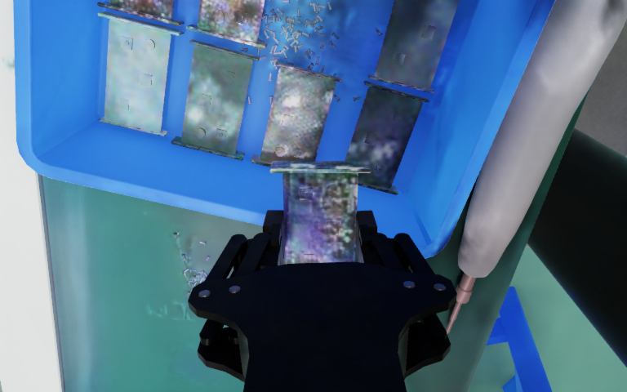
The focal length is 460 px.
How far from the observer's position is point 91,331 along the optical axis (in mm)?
365

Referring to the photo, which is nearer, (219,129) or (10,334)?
(219,129)

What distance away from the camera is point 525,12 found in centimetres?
20.5

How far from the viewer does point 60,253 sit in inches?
13.08

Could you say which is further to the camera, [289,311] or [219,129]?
[219,129]

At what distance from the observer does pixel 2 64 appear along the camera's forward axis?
26.9 cm

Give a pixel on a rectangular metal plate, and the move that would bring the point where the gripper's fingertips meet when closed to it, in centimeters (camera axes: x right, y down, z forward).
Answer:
(414, 64), offset (5.5, -9.0, 4.0)

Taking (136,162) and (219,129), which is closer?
(136,162)

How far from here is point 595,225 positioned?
368 millimetres

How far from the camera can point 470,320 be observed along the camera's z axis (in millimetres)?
358

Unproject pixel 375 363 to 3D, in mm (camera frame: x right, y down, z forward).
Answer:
(17, 46, 125)

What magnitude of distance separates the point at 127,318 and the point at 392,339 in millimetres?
287

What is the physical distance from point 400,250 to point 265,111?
0.138 meters

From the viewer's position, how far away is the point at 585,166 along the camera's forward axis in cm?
42.7

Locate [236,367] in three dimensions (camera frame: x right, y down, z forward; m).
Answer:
(-0.026, 0.058, 0.154)

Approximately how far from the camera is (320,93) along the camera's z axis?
27.1 centimetres

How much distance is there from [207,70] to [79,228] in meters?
0.154

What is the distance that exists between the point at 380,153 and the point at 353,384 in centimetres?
18.7
